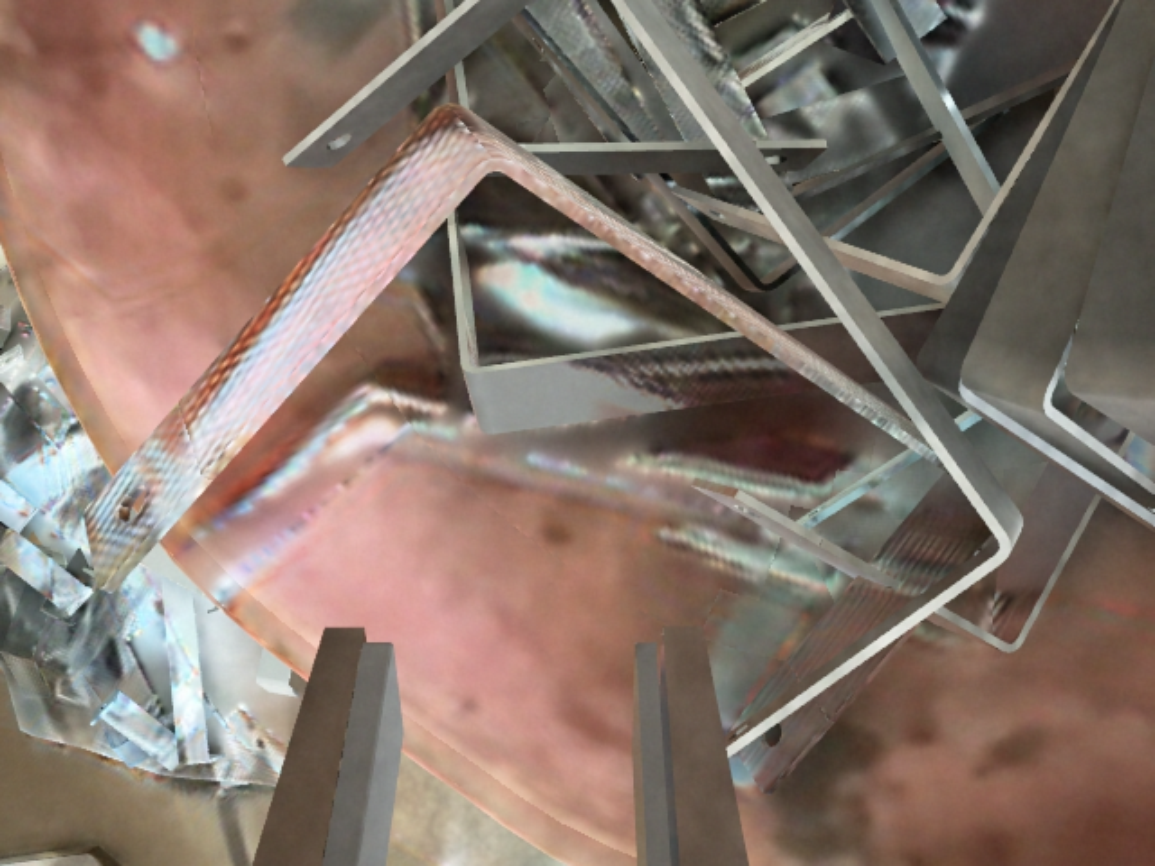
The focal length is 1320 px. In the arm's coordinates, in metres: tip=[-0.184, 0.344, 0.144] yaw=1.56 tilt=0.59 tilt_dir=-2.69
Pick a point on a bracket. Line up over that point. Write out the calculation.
Bracket: pixel (944, 287)
Where the gripper would land: (725, 498)
Offset right in the image ≈ 0.040 m
Offset up in the image ≈ 0.040 m
Image right, in the arm's axes = (cos(yaw), sin(yaw)) = (cos(1.56), sin(1.56)) = (0.011, 1.000)
Image up, in the arm's axes = (-sin(yaw), cos(yaw)) = (-1.000, 0.011)
Move = offset right × image right + offset up × image up = 0.040 × (0.011, 1.000) + 0.040 × (-1.000, 0.011) = (-0.040, 0.040) m
Target = tip + move = (-0.184, 0.344) + (-0.040, 0.040) = (-0.224, 0.384) m
Distance to move = √((-0.040)² + 0.040²) = 0.057 m
Already lined up (within 0.02 m)? 0.057 ≥ 0.02, so no
